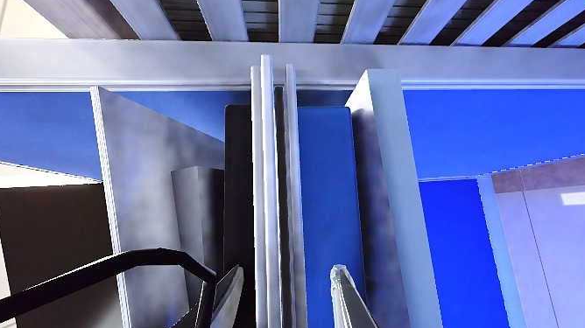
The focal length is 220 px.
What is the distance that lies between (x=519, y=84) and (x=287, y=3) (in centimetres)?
20.4

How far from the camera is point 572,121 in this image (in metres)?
0.268

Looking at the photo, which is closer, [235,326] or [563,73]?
[235,326]

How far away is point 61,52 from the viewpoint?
0.153 metres

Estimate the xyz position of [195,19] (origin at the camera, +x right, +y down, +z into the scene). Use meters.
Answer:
(-0.072, -0.108, 0.170)

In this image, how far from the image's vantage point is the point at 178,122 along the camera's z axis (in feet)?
0.469

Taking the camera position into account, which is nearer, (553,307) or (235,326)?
(235,326)

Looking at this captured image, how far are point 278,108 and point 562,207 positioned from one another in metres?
0.925

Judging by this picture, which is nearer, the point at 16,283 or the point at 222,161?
the point at 222,161

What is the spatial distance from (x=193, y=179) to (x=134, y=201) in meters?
0.028

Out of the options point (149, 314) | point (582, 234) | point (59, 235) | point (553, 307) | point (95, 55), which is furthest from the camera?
point (553, 307)

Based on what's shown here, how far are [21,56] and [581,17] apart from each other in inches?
16.64

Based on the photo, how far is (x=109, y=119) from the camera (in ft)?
0.307

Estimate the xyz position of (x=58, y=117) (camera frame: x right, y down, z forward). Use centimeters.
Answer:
(-20.2, -3.9, 19.9)

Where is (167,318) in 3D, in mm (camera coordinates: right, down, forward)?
(-50, 63, 88)

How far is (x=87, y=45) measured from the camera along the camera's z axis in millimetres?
155

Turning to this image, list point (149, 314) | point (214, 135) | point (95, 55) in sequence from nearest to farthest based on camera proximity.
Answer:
1. point (149, 314)
2. point (95, 55)
3. point (214, 135)

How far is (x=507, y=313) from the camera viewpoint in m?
0.668

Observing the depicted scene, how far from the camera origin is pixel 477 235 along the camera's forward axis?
72.5cm

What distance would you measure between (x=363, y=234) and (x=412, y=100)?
138 mm

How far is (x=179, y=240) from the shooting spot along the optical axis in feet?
0.356

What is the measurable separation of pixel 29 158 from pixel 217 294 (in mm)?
395

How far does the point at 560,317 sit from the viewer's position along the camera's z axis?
0.576 m
